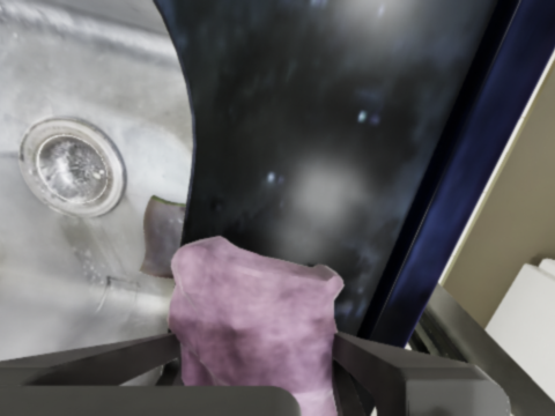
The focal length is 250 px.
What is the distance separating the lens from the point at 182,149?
0.967 ft

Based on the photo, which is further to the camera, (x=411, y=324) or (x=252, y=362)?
(x=411, y=324)

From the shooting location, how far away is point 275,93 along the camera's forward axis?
0.314ft

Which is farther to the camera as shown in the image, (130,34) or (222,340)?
(130,34)

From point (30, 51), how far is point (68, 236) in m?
0.206

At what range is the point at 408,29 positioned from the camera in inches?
3.44

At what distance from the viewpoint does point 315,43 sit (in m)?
0.090

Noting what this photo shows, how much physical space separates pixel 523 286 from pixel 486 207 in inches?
15.71

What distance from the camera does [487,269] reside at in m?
1.093

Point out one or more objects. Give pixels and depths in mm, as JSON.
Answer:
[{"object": "steel drain strainer", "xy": [86, 170], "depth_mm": 331}]

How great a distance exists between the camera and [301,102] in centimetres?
9.6

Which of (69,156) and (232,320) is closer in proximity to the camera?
(232,320)

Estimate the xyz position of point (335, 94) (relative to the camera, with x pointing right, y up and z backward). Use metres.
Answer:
(0.022, 0.043, -0.095)

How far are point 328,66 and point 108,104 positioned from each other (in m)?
0.286

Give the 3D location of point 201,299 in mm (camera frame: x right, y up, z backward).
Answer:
(-26, -32, -89)

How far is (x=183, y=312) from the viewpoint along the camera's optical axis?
10.1 centimetres

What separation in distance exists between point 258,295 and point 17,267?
0.423m

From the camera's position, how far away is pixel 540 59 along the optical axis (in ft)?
0.267
